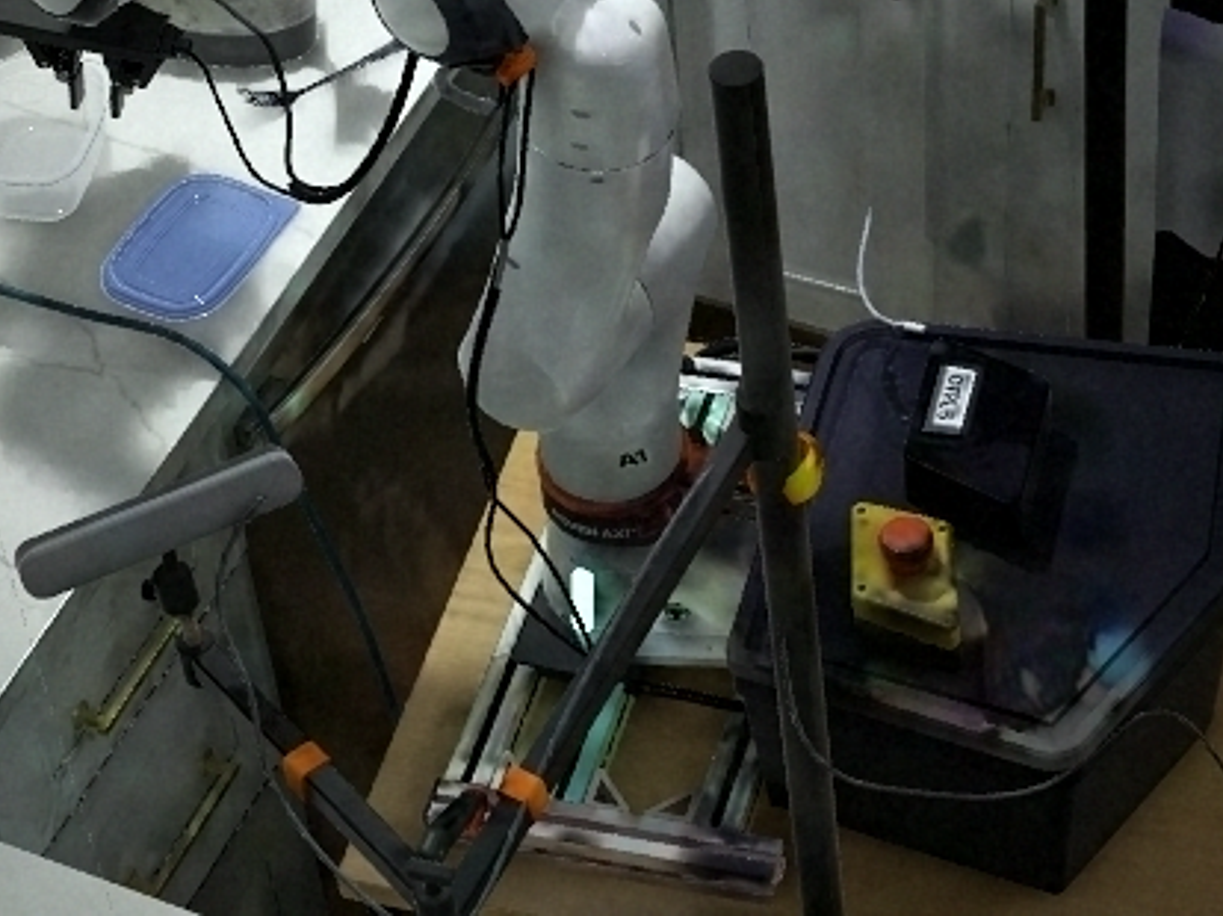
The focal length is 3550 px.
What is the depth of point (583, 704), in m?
2.12
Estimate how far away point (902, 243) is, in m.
3.77
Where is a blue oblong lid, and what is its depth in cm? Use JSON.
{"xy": [234, 231], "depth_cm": 295.9}
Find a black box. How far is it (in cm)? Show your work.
Pixel: (1002, 406)
Opposite edges: (910, 425), (1042, 461)
Span in the image = √((1042 - 910)² + (461 - 425)²) = 137 px
Real span ≈ 10.2 cm
Depth = focal length · real span / span in the image = 3550 · 10.2 / 137 = 264.3 cm
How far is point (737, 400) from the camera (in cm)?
220.8
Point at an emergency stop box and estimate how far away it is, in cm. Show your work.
Pixel: (899, 624)
Opposite edges: (898, 511), (909, 658)
Span in the image = √((909 - 898)² + (658 - 511)²) = 147 px
Real span ≈ 10.8 cm
Depth = focal length · real span / span in the image = 3550 · 10.8 / 147 = 260.8 cm
